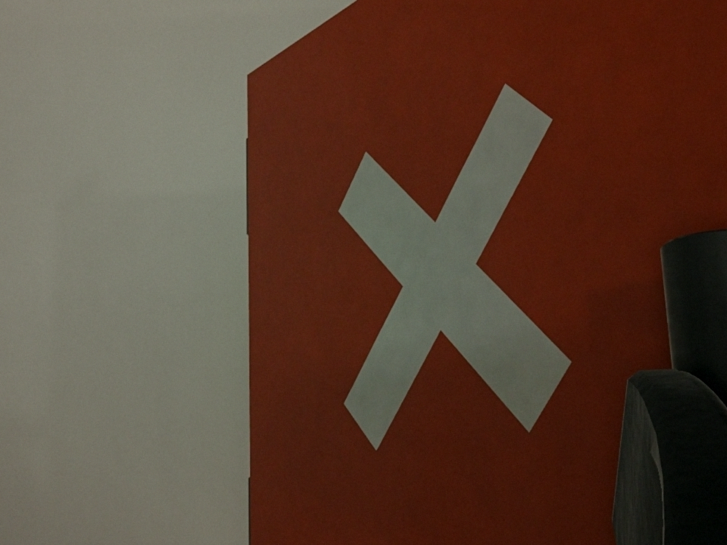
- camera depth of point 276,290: 23.5cm.
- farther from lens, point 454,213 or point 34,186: Point 34,186.
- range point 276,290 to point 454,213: 5.9cm.
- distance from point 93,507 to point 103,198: 10.6cm.
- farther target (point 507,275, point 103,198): Point 103,198.
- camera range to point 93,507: 34.6cm.
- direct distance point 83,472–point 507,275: 21.8cm.
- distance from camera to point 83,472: 34.9cm.
